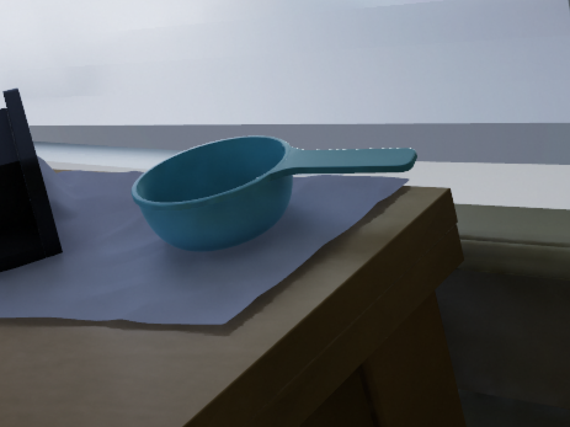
further back: the teal measuring scoop at pixel x=256, y=188 or the black bracket at pixel x=21, y=217:
The black bracket
camera-nearest of pixel x=197, y=332 and pixel x=560, y=350:
Pixel x=197, y=332
range to pixel x=172, y=213:
17.3 inches
